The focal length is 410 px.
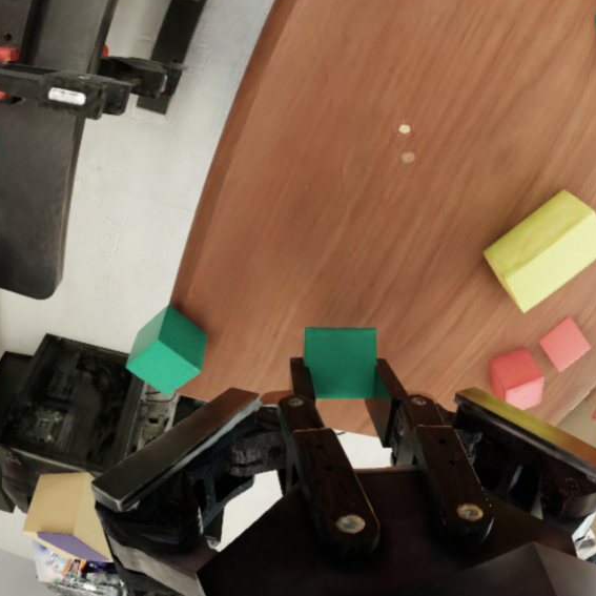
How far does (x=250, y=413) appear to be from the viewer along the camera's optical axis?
0.115 meters

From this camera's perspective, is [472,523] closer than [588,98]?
Yes

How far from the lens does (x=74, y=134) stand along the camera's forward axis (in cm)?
19.2

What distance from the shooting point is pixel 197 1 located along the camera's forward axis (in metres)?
0.644

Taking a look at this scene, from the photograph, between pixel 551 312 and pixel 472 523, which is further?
pixel 551 312

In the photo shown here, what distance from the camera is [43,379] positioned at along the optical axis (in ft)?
3.319

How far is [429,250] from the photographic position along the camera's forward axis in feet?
0.657

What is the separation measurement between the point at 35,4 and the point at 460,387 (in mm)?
351

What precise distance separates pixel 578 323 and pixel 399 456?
0.207m

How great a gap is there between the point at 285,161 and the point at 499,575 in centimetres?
16.5

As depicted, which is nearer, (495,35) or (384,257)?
(495,35)

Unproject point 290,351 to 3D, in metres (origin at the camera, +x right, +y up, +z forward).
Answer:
(-0.004, -0.031, 0.234)

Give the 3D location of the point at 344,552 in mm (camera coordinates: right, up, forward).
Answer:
(9, -46, 63)

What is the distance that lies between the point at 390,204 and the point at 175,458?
14.7cm

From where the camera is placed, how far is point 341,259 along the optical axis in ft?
0.658

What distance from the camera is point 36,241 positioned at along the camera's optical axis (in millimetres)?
226

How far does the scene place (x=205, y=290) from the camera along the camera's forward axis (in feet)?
0.676
